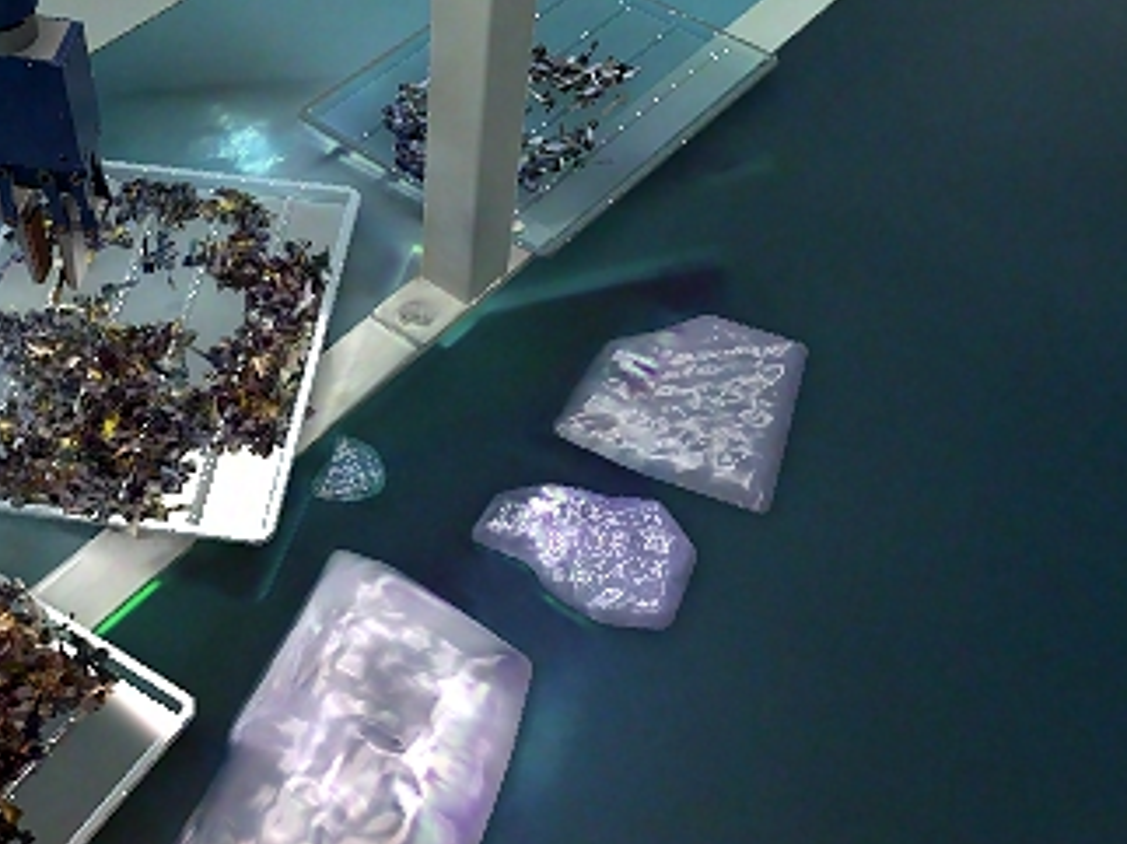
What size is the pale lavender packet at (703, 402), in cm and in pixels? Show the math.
Actual span ≈ 13.2 cm
Opposite edges: (588, 364), (787, 430)
Span in pixels = √((787 − 588)² + (430 − 364)²) = 210 px
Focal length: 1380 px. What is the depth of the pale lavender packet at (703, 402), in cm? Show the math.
Depth = focal length × actual span / span in pixels = 1380 × 13.2 / 210 = 86.7 cm
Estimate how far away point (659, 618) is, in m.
0.777
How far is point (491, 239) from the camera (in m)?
0.898
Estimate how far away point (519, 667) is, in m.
0.756
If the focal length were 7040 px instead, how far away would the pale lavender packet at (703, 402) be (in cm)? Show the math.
Depth = focal length × actual span / span in pixels = 7040 × 13.2 / 210 = 442.5 cm
